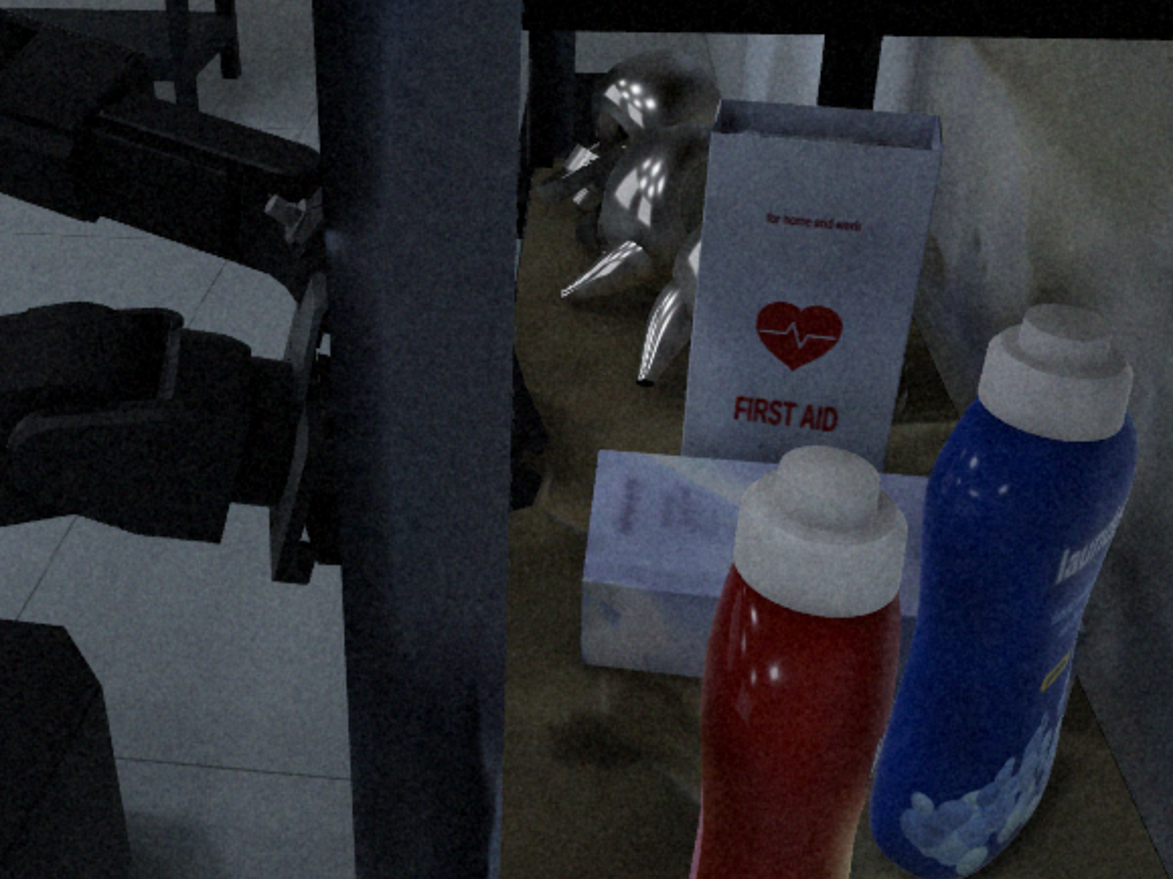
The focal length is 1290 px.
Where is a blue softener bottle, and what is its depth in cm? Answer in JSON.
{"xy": [989, 632], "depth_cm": 45.3}
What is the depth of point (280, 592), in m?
1.52
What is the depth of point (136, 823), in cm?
122.7
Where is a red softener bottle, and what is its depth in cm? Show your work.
Location: (787, 742)
Opposite edges: (697, 836), (850, 862)
Size in pixels = sqrt((850 - 697)^2 + (862 - 836)^2) = 155 px
Actual size ≈ 4.6 cm
Depth = focal length * actual size / size in pixels = 1290 * 4.6 / 155 = 38.3 cm
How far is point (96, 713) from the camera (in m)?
1.05
